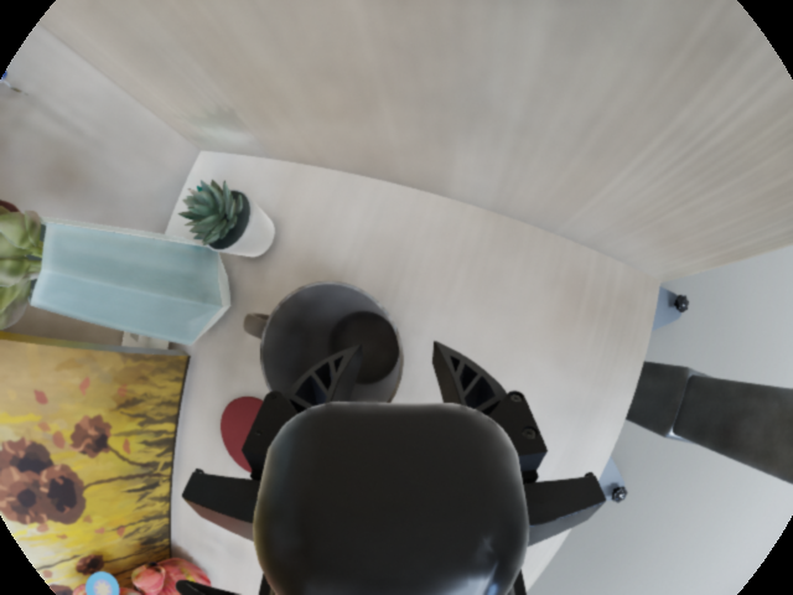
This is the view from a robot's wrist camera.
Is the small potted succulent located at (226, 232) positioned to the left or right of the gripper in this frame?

left

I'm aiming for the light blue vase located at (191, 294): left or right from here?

left

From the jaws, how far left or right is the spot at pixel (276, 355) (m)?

left 0.078

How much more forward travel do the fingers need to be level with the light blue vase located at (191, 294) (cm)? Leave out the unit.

5.3

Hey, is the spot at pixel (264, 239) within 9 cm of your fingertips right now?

No

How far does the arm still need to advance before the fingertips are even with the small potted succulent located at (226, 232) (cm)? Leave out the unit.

8.5

